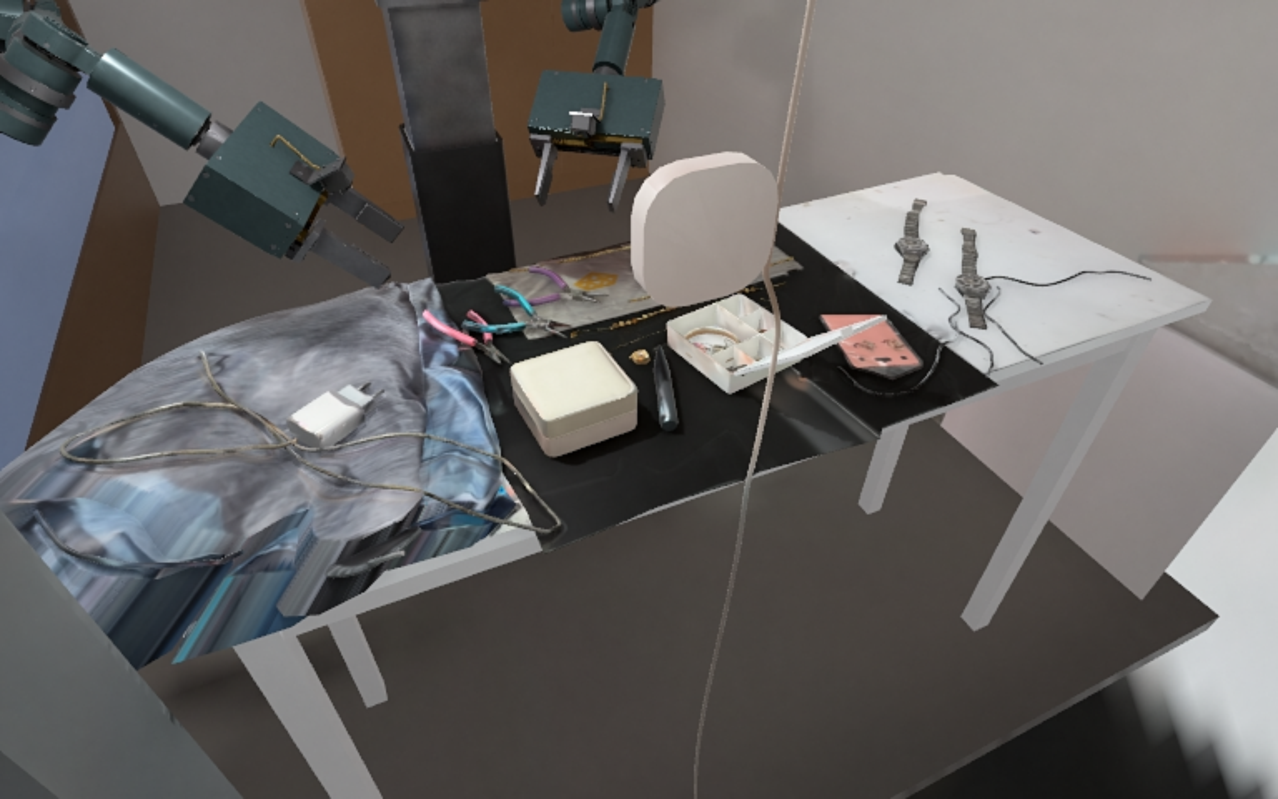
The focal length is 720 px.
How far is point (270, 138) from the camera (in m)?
0.656
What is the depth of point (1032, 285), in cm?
92.5
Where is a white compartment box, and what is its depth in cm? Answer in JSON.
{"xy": [723, 315], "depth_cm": 82.2}
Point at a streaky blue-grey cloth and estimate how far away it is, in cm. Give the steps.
Pixel: (252, 595)
Endpoints: (223, 578), (262, 637)
Size in the image = √((262 - 223)² + (637 - 578)²) = 71 px
Physical size ≈ 5.2 cm
Depth = focal length · physical size / size in the image = 720 · 5.2 / 71 = 52.7 cm
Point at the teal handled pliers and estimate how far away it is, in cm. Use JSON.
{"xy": [536, 318], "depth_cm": 83.1}
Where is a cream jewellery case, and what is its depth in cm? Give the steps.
Pixel: (558, 398)
Endpoints: (521, 415), (630, 378)
Size in the image = √((630 - 521)² + (415 - 378)²) = 115 px
Physical size ≈ 11.2 cm
Depth = focal length · physical size / size in the image = 720 · 11.2 / 115 = 70.1 cm
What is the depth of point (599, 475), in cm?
65.6
